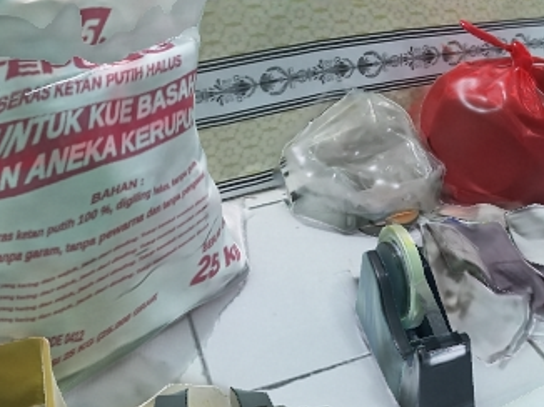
- Which sits nearest the claw tips: the point at (x=232, y=247) or the black tape dispenser @ (x=413, y=349)? Reply in plain English.
- The hand is nearer to either the point at (x=232, y=247) or the black tape dispenser @ (x=413, y=349), and that one is the black tape dispenser @ (x=413, y=349).
- distance left right from fingers to the white flour sack @ (x=37, y=32)? Reply in plain English.
- To line the gripper up with the white flour sack @ (x=37, y=32), it needs to move 4.7in left.
- After going 3.5in forward, am I still short of the white flour sack @ (x=37, y=32)? (yes/no)
- Yes.
